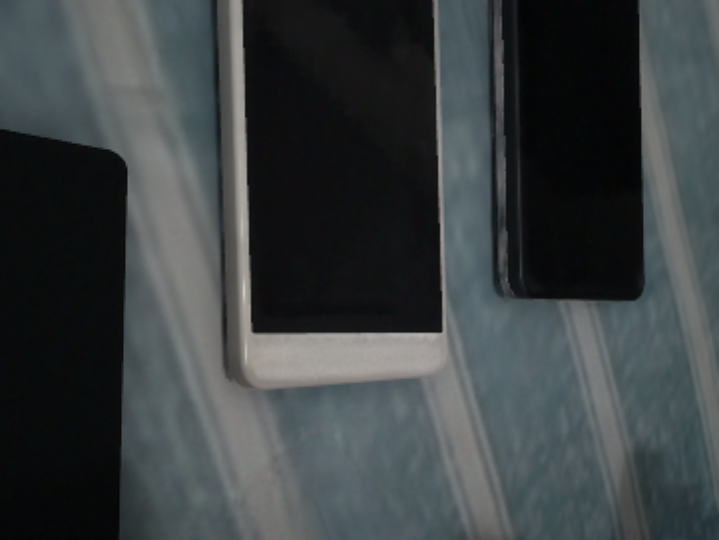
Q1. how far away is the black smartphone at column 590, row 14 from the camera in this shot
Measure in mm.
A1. 331

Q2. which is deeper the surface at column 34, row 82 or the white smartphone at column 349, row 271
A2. white smartphone at column 349, row 271

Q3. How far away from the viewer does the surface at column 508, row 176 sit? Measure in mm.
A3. 303

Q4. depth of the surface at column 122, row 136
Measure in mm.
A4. 222

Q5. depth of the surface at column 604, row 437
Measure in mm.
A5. 346

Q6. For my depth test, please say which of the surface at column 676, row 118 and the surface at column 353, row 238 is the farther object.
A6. surface at column 676, row 118

